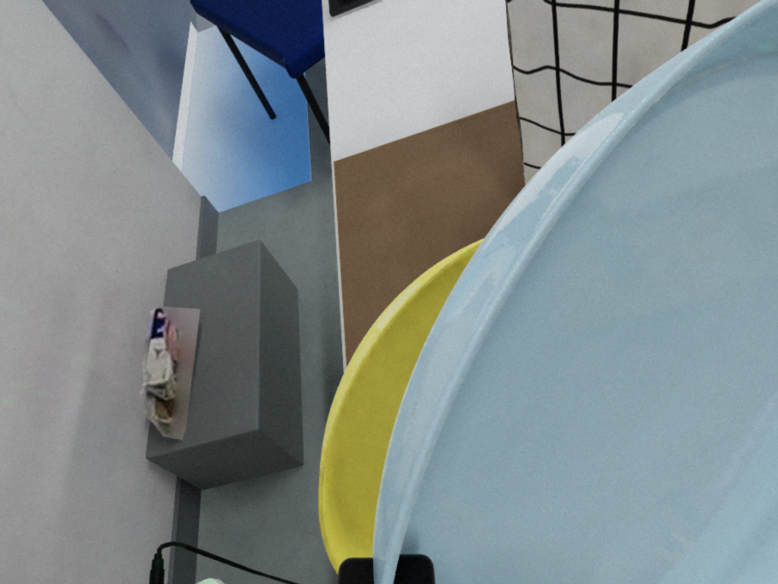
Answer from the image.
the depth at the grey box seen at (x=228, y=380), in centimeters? 125.0 centimeters.
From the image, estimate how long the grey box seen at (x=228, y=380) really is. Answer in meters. 0.531 meters.
